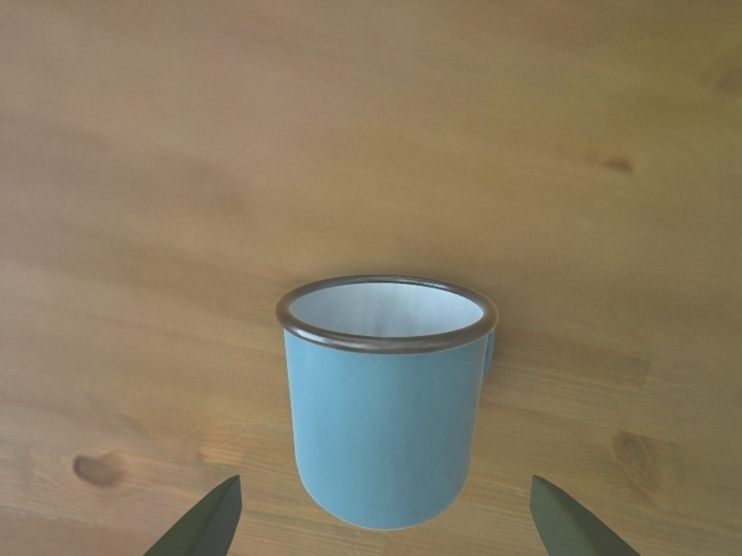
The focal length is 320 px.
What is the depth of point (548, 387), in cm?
19.2
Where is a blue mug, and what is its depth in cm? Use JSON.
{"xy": [413, 423], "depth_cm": 10.4}
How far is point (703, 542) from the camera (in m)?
0.209
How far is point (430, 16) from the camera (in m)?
0.161
